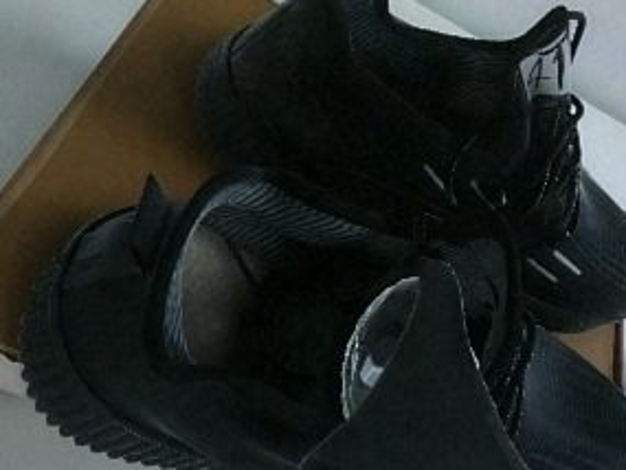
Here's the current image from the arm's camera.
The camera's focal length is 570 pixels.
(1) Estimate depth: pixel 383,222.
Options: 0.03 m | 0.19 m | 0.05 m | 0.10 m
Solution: 0.19 m
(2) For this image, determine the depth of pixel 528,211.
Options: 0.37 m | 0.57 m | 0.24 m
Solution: 0.24 m
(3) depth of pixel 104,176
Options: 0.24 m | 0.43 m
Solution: 0.24 m
